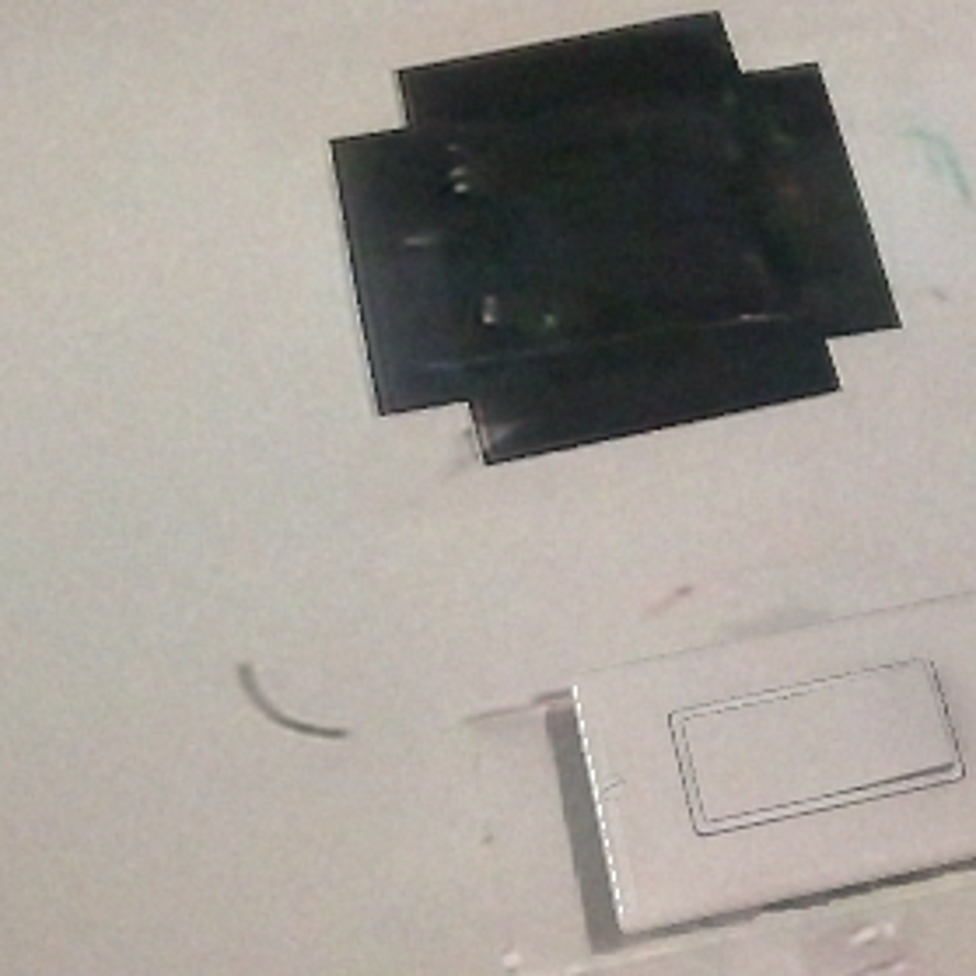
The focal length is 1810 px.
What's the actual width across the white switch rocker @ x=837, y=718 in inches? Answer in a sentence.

Measured across, the white switch rocker @ x=837, y=718 comes to 1.1 inches.

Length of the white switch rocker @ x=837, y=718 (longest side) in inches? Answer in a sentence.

The real-world length of the white switch rocker @ x=837, y=718 comes to approximately 2.4 inches.

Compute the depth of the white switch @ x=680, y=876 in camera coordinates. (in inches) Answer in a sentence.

The distance from the camera to the white switch @ x=680, y=876 is 16.5 inches.

